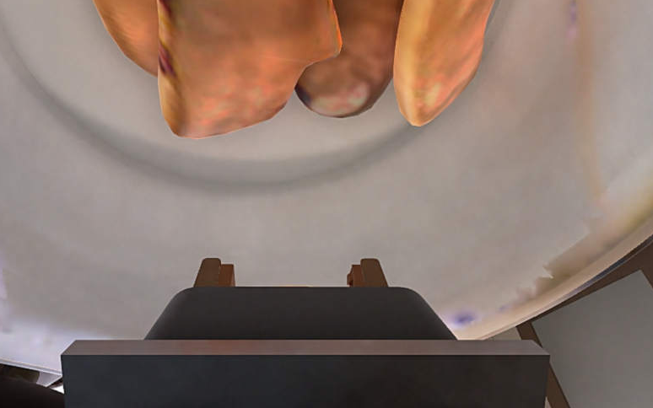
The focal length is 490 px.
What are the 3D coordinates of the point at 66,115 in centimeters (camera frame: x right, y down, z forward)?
(-9.3, -3.2, 17.2)

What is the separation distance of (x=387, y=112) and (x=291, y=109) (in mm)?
38

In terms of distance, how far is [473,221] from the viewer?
0.565ft

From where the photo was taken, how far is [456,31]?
146mm

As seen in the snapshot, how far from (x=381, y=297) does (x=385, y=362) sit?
1.5cm

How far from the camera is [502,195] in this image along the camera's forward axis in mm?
166

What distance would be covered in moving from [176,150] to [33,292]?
0.08 meters

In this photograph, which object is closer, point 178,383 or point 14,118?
point 178,383

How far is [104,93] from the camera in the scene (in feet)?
0.56

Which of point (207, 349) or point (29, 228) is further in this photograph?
point (29, 228)

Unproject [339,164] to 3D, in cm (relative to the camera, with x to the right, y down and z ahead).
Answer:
(0.5, -1.7, 21.5)

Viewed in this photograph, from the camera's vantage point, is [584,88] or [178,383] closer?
[178,383]

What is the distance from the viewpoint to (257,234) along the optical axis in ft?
0.67

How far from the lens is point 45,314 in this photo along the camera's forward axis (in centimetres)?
13.8

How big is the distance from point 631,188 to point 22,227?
0.17m

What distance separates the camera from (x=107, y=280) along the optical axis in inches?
6.23

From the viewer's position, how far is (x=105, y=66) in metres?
0.16

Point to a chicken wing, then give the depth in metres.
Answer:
[215,37], 0.133 metres
